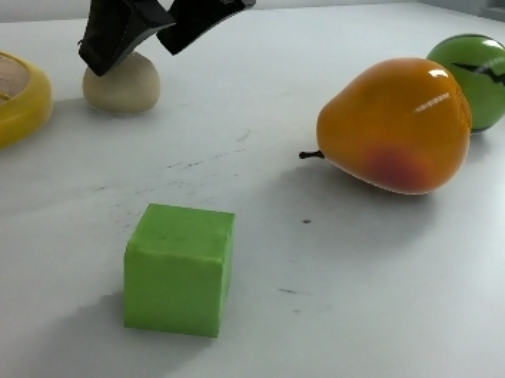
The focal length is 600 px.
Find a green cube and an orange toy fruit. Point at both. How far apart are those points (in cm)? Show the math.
Green cube: at (170, 281), depth ≈ 20.8 cm
Orange toy fruit: at (398, 110), depth ≈ 31.3 cm
Gap in the image plane ≈ 11.5 cm
Depth gap = 31.3 − 20.8 = 10.5 cm
Distance = √(gap in the image plane² + depth gap²) = √(11.5² + 10.5²) = 15.6 cm
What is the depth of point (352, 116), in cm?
32.9
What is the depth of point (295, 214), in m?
0.313
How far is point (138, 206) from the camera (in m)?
0.298
